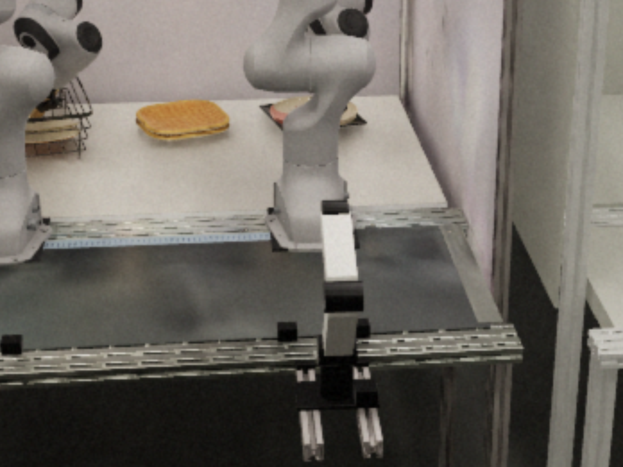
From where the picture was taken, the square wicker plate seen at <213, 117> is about 3.28 meters away.
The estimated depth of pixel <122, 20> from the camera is 3.39 meters.
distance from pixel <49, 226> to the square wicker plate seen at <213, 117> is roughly 0.66 meters
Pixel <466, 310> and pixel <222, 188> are 0.75 meters apart.
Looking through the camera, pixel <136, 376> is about 2.25 meters away.
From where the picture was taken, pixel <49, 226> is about 2.75 meters away.
